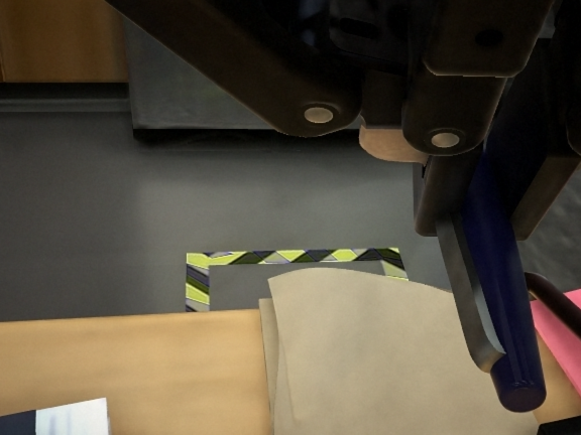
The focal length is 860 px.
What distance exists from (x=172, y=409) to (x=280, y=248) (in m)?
1.73

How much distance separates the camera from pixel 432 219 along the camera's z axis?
0.15 metres

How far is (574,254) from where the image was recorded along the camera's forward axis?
200.0 centimetres

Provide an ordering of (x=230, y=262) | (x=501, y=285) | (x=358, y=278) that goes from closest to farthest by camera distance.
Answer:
(x=501, y=285) → (x=358, y=278) → (x=230, y=262)

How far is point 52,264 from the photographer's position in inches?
75.61

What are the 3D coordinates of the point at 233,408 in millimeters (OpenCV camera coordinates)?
(-18, 59, 269)

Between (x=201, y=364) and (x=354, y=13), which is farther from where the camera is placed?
(x=201, y=364)

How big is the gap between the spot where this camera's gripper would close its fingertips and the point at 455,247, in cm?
2.6

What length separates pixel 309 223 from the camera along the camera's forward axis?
2.08m

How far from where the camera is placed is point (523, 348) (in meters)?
0.12

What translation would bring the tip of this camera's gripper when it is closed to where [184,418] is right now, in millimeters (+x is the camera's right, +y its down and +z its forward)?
(-67, 66, 99)

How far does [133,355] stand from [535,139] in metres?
0.19

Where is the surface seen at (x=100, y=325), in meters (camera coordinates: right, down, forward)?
(-0.065, 0.037, 0.299)

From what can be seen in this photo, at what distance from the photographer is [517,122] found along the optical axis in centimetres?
14.6

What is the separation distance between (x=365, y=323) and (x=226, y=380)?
5.0 cm

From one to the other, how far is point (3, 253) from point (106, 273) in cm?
25.0

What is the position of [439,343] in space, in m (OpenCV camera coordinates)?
(0.050, 0.042, 0.287)

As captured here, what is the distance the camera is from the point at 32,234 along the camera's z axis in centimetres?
201.7

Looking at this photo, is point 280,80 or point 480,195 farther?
point 480,195

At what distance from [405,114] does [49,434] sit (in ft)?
0.52

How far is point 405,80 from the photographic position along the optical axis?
0.12 metres

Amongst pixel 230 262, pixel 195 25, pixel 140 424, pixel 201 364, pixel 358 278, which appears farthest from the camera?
pixel 230 262

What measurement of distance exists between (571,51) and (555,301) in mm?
184

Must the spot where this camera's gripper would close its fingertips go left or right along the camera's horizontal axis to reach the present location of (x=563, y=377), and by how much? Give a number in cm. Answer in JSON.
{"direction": "right", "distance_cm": 5.5}

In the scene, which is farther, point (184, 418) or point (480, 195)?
point (184, 418)

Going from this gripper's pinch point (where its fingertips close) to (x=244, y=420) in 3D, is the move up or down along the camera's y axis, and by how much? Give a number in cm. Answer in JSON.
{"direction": "down", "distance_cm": 6.7}

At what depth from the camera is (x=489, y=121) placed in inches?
4.60
